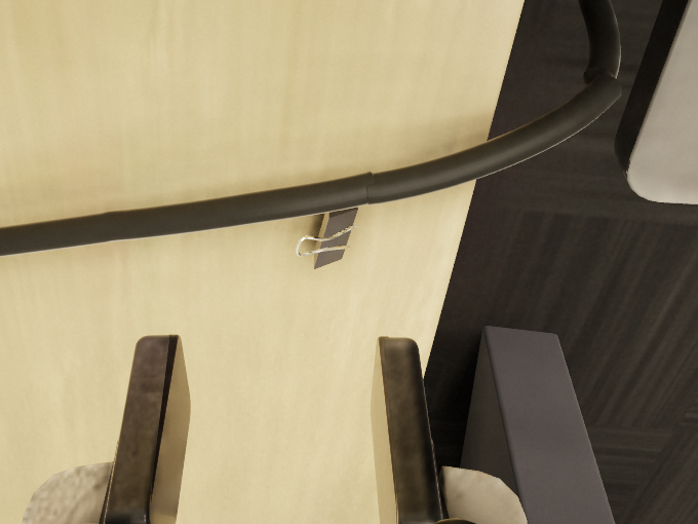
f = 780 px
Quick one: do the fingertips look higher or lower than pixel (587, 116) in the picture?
lower
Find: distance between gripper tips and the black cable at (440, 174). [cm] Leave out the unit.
7.7
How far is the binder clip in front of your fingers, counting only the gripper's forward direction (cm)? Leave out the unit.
7.7
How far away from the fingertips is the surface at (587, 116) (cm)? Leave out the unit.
10.8
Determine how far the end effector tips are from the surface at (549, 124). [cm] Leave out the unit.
10.0
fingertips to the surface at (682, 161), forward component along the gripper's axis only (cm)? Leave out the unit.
17.3
